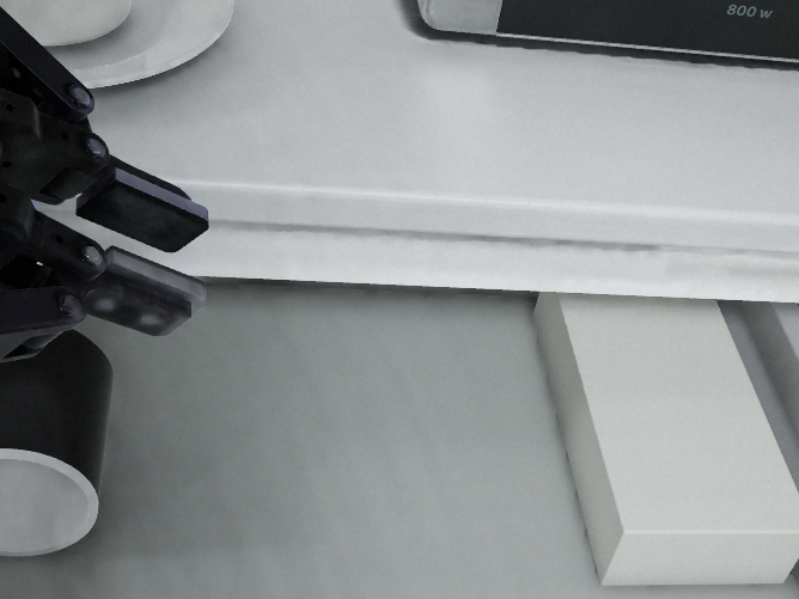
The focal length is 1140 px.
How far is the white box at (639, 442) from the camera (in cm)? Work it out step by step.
Physical span ≈ 11.8 cm
Edges: (569, 460), (764, 411)
Span in pixels = √((764 − 569)² + (460 − 411)²) = 201 px
Depth = focal length × physical span ÷ span in pixels = 1140 × 11.8 ÷ 201 = 66.9 cm
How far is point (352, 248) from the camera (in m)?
0.569
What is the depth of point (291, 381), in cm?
69.2
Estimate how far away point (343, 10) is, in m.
0.638
